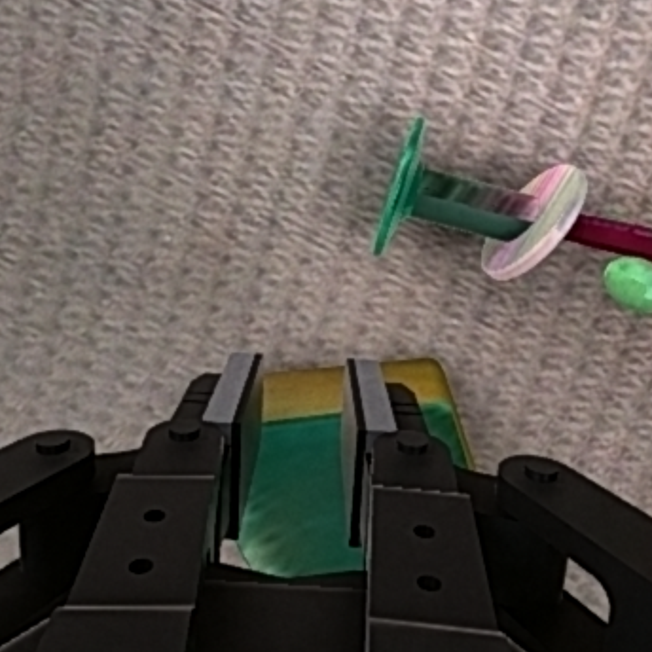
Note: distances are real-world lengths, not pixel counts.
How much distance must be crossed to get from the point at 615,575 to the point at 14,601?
8.1 centimetres

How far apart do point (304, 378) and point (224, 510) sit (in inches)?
4.17

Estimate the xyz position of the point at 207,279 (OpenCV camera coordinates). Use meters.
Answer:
(-0.037, -0.015, 0.221)

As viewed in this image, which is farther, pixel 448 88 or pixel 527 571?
pixel 448 88

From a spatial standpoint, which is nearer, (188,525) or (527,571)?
(188,525)

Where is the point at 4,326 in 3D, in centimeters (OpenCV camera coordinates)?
(-10.2, 0.0, 22.6)

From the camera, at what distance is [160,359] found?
0.752ft

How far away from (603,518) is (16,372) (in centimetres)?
19.0

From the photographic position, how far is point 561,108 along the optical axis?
0.21 metres

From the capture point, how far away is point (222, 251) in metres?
0.22

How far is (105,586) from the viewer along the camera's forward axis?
0.234ft

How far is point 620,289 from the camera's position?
17.1cm

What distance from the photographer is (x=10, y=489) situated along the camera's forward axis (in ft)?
0.31

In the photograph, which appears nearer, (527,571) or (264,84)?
(527,571)

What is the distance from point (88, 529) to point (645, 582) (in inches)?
2.92

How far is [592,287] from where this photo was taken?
22.2 cm

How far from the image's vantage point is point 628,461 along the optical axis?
0.788ft
